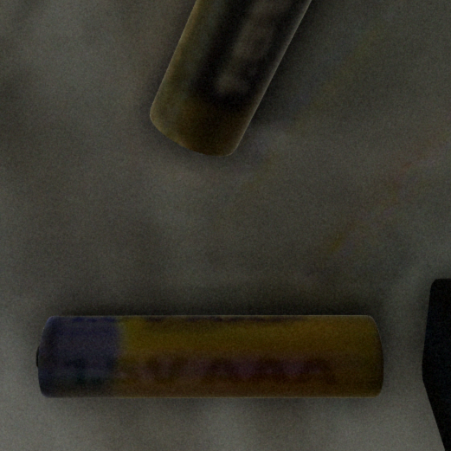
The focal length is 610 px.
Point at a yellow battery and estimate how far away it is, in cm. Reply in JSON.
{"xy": [164, 364], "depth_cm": 7.5}
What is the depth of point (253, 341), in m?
0.076
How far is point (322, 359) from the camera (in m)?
0.075
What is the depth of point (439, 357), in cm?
7.3
